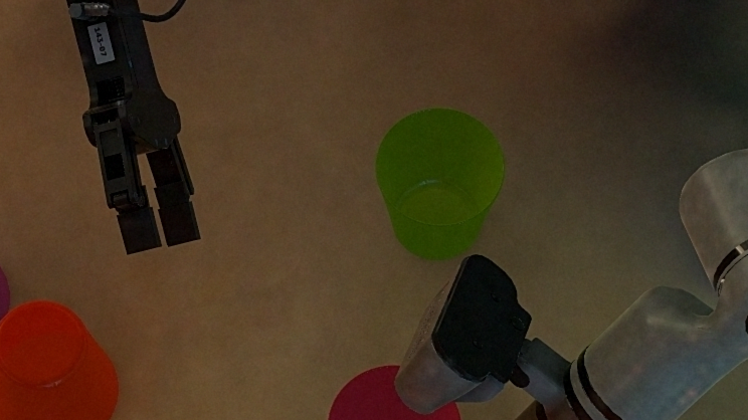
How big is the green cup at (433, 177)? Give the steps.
True span ≈ 9.1 cm
Edge pixels: (401, 244), (466, 113)
Span in the image = √((466 − 401)² + (244 − 113)²) = 146 px
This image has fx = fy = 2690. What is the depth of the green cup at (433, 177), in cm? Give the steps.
Depth = focal length × true span ÷ span in the image = 2690 × 9.1 ÷ 146 = 167.7 cm
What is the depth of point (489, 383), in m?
1.31
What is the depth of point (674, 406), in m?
1.32
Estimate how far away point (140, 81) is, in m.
1.42
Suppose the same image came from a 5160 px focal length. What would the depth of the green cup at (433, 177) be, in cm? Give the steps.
Depth = focal length × true span ÷ span in the image = 5160 × 9.1 ÷ 146 = 321.6 cm
